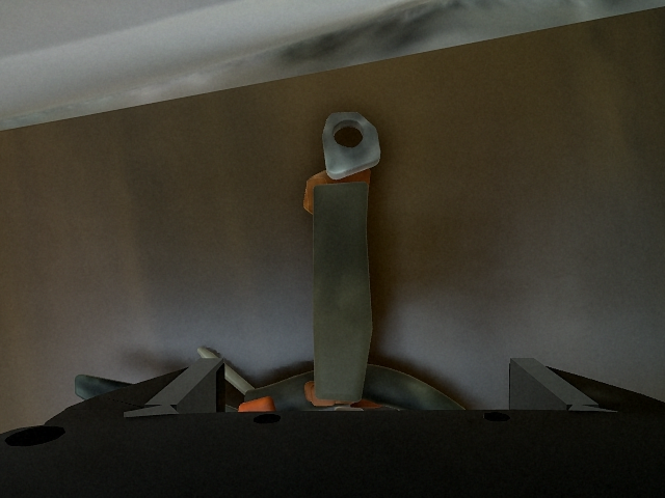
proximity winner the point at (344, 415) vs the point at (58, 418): the point at (344, 415)
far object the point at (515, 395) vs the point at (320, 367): the point at (320, 367)
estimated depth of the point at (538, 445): 5 centimeters
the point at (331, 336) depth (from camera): 20 centimeters
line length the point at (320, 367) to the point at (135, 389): 9 centimeters
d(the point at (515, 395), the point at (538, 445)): 9 centimeters
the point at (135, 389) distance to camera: 12 centimeters
